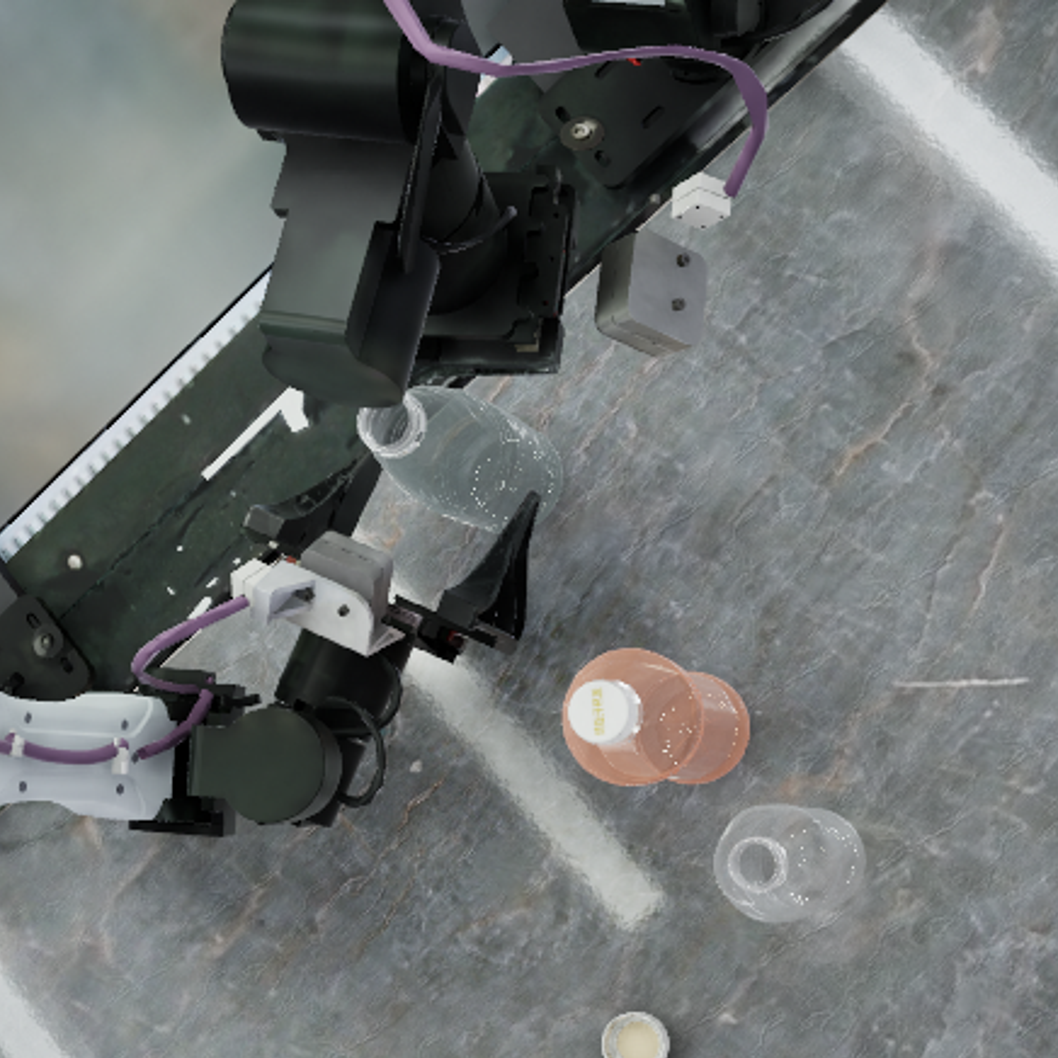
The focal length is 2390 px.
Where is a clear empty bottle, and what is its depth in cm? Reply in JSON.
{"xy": [818, 848], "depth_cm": 115.1}
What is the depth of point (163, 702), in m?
1.225
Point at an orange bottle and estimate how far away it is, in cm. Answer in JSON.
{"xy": [709, 726], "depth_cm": 120.5}
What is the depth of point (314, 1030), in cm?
138.6
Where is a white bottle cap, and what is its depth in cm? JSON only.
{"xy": [600, 712], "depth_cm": 110.6}
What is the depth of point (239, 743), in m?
1.173
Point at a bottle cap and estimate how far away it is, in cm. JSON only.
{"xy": [629, 1054], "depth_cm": 130.4}
